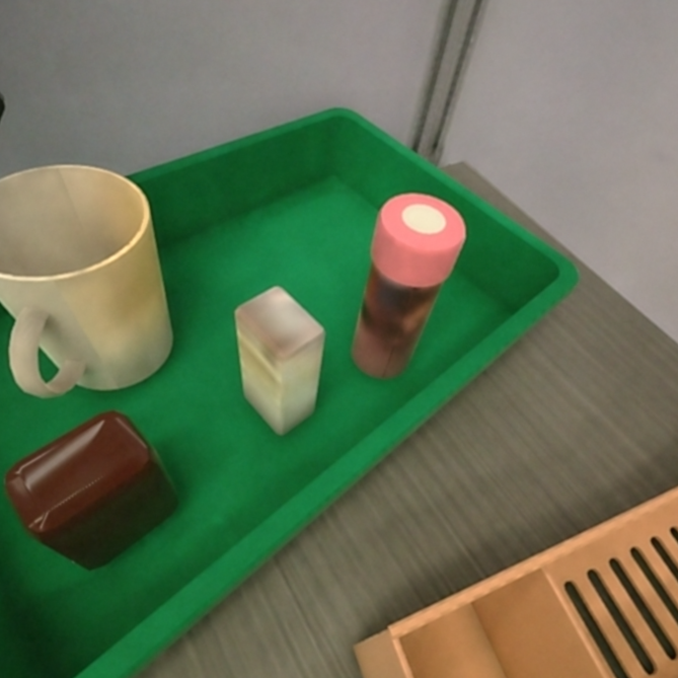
Prompt: Quick sanity check: the light orange organizer at x=476, y=666 more than 0.1 m out from the camera? (Y/N)
Response: Y

Prompt: Judging from the image, how far is the small pale box at x=277, y=336 from the dark reddish-brown block at x=100, y=495? Tell me briefly.
Response: 0.094 m

Prompt: Is it the small pale box at x=277, y=336 or the dark reddish-brown block at x=100, y=495 that's farther from the camera? Tell me briefly.
Response: The small pale box is the more distant one.

